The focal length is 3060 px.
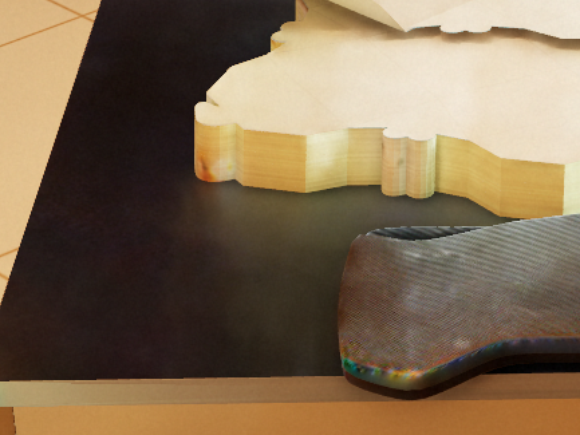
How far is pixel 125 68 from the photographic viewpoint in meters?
2.231

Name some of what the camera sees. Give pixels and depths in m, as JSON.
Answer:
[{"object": "dark grey folded cloth", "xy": [423, 313], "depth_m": 1.848}]

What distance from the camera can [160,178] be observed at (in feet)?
6.791

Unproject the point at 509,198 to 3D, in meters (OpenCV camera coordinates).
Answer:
(0.143, -0.012, 1.984)

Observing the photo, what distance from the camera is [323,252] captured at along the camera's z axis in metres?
1.962

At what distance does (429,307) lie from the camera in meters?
1.855

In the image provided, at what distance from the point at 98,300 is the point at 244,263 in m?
0.099

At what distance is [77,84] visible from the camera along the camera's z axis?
2211 millimetres

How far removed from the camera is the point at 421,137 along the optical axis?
79.23 inches

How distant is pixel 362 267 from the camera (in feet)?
6.251

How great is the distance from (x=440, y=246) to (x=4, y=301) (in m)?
0.276

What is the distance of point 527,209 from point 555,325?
172 mm

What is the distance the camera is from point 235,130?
6.738 ft

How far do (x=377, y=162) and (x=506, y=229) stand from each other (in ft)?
0.444

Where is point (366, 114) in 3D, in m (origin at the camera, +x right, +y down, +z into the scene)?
(0.051, -0.069, 2.049)
